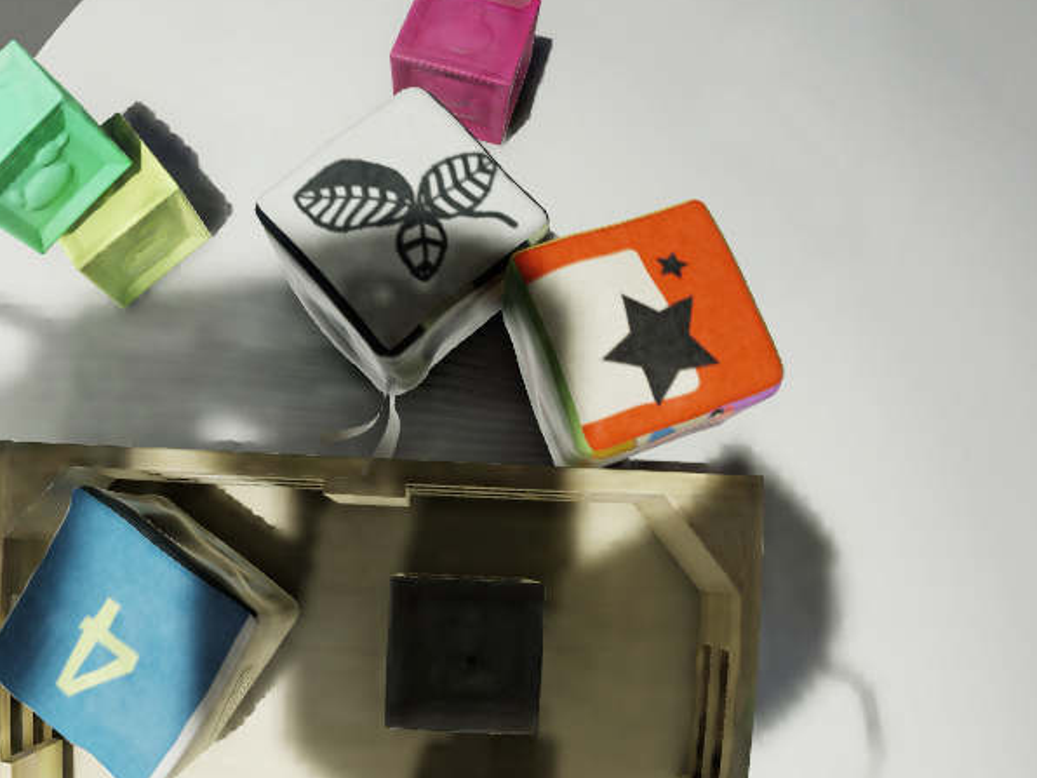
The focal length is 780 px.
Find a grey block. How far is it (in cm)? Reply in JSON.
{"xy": [446, 650], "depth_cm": 27.0}
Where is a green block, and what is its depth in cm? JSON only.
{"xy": [42, 150], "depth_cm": 24.9}
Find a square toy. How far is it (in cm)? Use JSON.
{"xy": [159, 622], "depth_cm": 24.1}
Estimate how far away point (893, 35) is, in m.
0.369
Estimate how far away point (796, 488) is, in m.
0.335
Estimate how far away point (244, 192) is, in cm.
34.8
